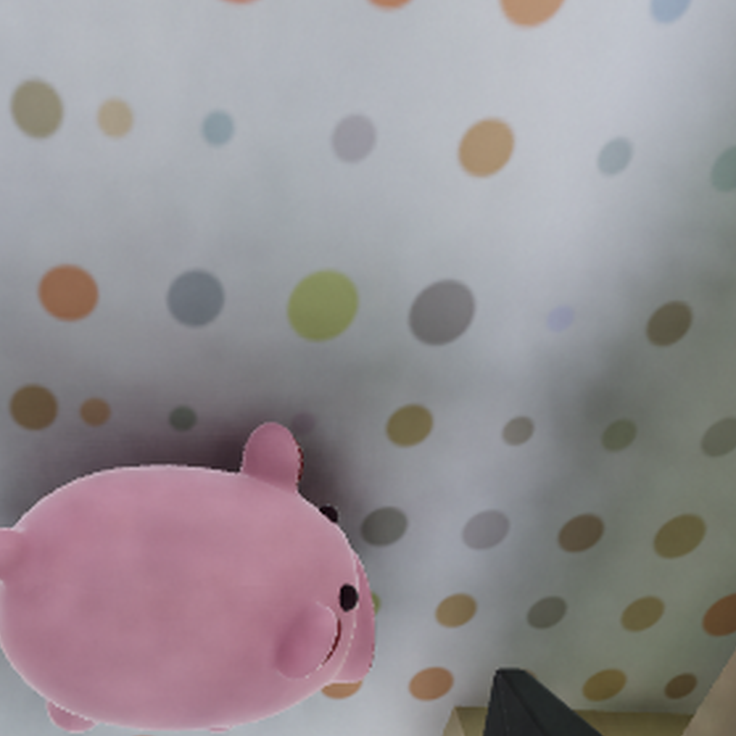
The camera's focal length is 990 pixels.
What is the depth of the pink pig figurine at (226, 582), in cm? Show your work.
Actual span: about 4.3 cm
Edges: (1, 648), (350, 546)
Apparent span = sqrt((350 - 1)^2 + (648 - 546)^2) = 364 px
Distance from the camera = focal length * actual span / apparent span = 990 * 4.3 / 364 = 11.7 cm
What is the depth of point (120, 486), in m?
0.115
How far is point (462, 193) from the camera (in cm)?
11.4
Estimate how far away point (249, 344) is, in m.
0.123
